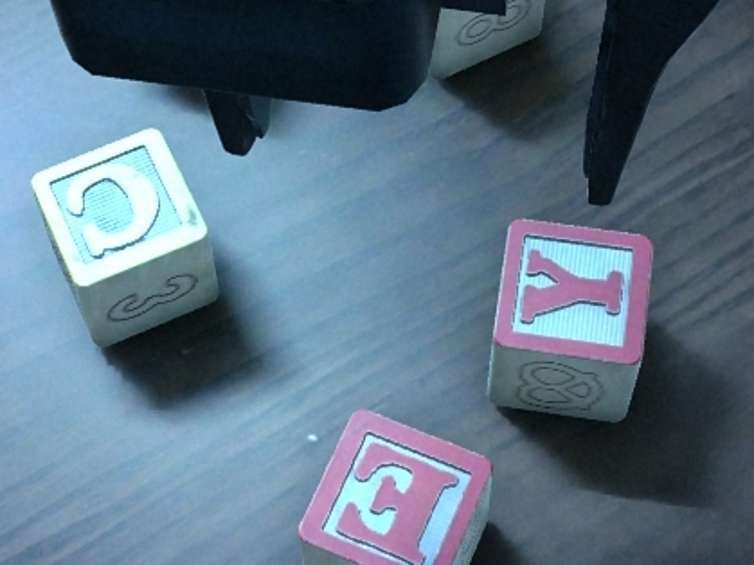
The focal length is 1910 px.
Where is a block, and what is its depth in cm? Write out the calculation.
Pixel: (153, 245)
Endpoints: (93, 151), (165, 321)
Apparent size = √((165 - 93)² + (321 - 151)²) = 185 px
True size ≈ 4.1 cm
Depth = focal length × true size / apparent size = 1910 × 4.1 / 185 = 42.3 cm
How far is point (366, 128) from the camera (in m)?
0.445
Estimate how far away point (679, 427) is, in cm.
40.5
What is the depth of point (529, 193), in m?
0.434
